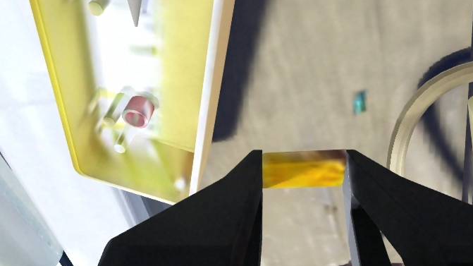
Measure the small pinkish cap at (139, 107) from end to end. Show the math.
Physical size ≈ 1.4 cm
Opposite edges: (131, 126), (145, 97)
Size in pixels = √((145 - 131)² + (126 - 97)²) = 32 px
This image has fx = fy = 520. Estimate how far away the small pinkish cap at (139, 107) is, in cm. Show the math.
Depth = focal length × physical size / size in pixels = 520 × 1.4 / 32 = 22.8 cm
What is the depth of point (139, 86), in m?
0.213
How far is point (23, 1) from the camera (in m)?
0.226
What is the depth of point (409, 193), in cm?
10.2
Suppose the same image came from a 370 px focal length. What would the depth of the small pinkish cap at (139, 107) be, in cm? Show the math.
Depth = focal length × physical size / size in pixels = 370 × 1.4 / 32 = 16.2 cm
